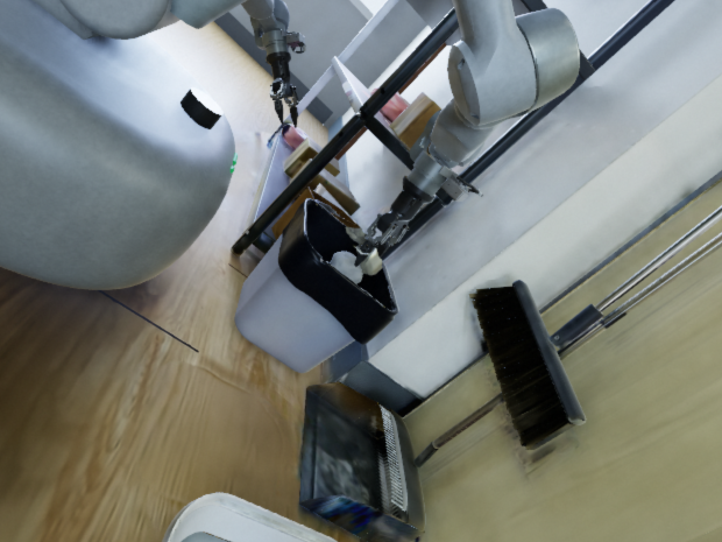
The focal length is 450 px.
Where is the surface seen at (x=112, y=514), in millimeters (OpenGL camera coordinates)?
(-268, -261, -479)

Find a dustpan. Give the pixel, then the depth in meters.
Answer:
[353, 464], 0.848 meters

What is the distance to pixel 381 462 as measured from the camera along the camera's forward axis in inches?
36.28

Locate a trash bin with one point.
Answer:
(296, 331)

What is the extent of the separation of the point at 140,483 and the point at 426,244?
727mm

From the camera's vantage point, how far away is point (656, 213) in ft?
2.626

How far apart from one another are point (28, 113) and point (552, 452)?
801 millimetres

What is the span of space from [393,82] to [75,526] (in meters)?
0.843

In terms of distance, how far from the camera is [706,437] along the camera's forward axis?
58.1 cm

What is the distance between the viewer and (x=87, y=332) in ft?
1.979

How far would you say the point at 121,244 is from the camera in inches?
20.98

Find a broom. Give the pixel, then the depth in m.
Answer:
(540,385), 0.694 m

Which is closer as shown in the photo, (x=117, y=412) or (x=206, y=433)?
(x=117, y=412)

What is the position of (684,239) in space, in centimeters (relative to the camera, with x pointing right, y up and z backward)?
(43.0, 4.3, -63.7)

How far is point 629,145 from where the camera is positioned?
74.7 cm

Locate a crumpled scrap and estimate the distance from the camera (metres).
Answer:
(346,267), 0.897 metres

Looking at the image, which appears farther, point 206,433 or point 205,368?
point 205,368

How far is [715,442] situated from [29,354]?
0.821 meters

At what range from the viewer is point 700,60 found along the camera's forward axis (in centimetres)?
75.2

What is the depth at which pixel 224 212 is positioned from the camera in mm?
1156

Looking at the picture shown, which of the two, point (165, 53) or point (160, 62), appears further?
point (165, 53)
